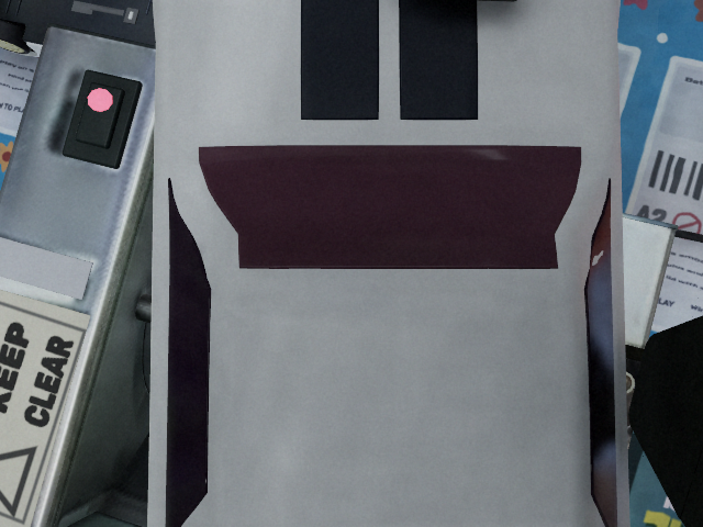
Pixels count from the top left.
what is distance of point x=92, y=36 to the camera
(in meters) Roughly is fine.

0.18 meters

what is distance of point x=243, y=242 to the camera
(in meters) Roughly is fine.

0.07 meters

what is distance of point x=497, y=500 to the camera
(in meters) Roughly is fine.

0.07 meters

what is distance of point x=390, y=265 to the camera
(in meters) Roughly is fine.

0.07 meters

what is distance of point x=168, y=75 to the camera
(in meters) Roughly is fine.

0.08 meters

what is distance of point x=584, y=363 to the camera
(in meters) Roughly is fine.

0.07 meters

